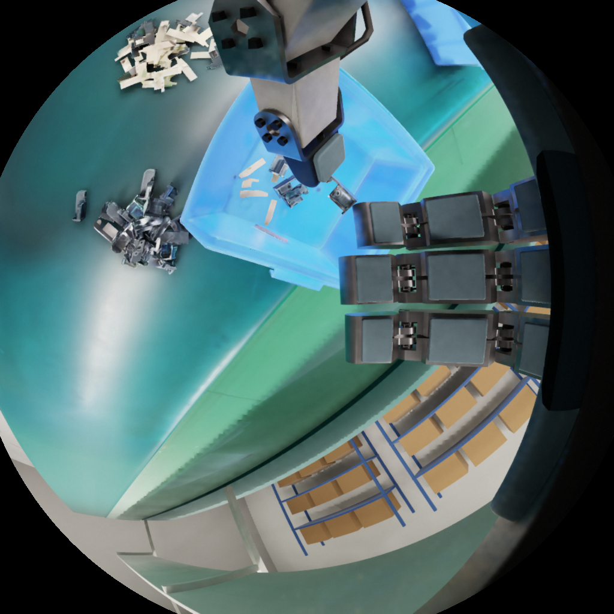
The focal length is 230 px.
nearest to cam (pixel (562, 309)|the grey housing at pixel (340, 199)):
pixel (562, 309)
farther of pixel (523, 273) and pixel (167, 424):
pixel (167, 424)
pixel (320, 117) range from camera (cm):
7
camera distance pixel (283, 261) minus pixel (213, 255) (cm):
-4
